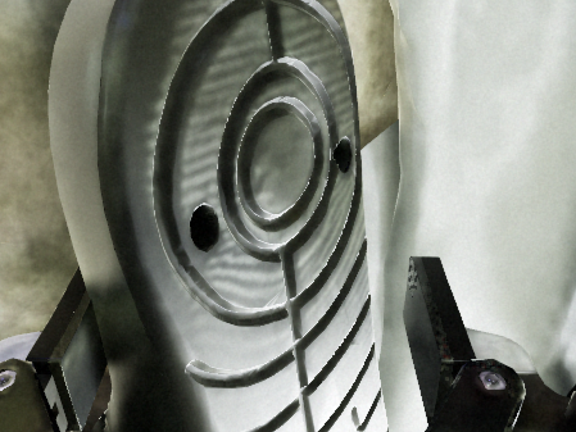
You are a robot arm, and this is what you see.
(1) I'm wondering how far pixel (448, 400) is from pixel (226, 205). Give it in mm.
Solution: about 59 millimetres
(2) I'm wondering how far pixel (548, 224) is from pixel (343, 412). Give it in mm.
Solution: about 112 millimetres
(3) I'm wondering how far pixel (196, 413) is from pixel (245, 251). Give it in mm.
Solution: about 38 millimetres
(4) Given 60 millimetres, is pixel (196, 413) nearer the camera than that? (yes/no)
Solution: no
